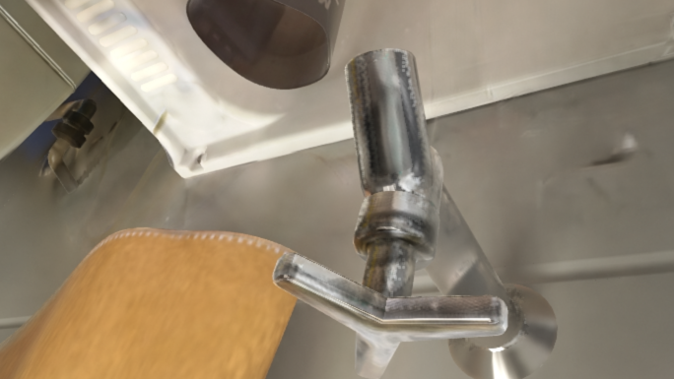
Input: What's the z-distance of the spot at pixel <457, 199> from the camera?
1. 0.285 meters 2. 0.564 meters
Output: 1.
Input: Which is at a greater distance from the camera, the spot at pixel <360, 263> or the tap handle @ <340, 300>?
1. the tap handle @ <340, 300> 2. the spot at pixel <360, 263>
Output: 2.
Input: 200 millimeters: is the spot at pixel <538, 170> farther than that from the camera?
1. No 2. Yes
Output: 2.
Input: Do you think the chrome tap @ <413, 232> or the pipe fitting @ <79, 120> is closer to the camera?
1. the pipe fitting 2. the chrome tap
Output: 2.
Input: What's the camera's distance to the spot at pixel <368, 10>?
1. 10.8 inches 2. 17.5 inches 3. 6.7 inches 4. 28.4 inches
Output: 2.
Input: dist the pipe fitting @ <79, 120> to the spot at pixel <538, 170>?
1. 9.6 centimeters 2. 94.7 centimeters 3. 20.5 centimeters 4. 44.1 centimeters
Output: 4.
